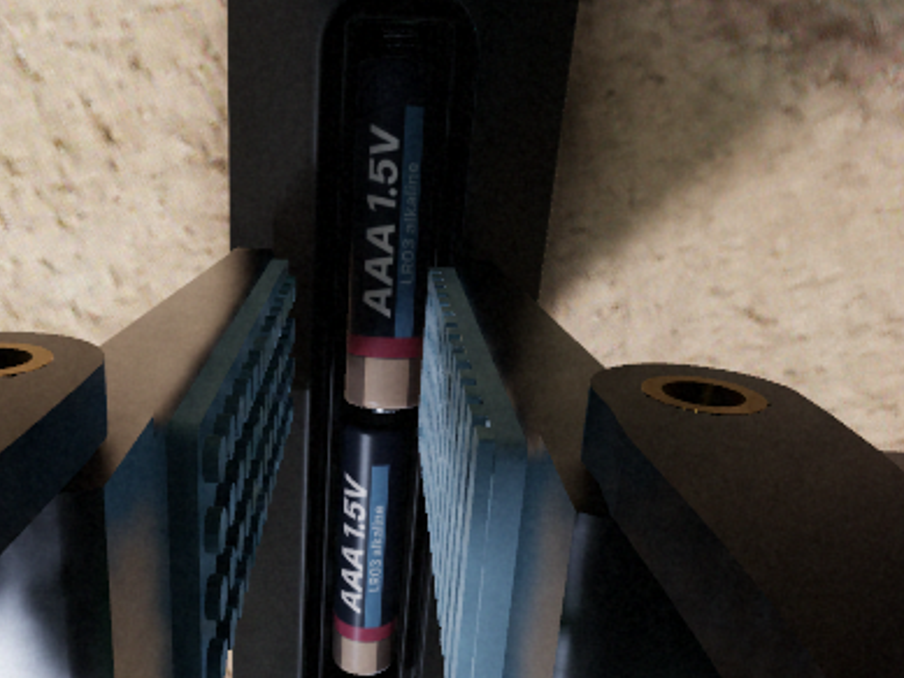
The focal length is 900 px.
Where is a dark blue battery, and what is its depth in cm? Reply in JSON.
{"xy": [400, 249], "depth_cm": 11.2}
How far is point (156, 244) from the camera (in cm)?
13.3
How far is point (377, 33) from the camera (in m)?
0.116
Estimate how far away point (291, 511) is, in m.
0.131
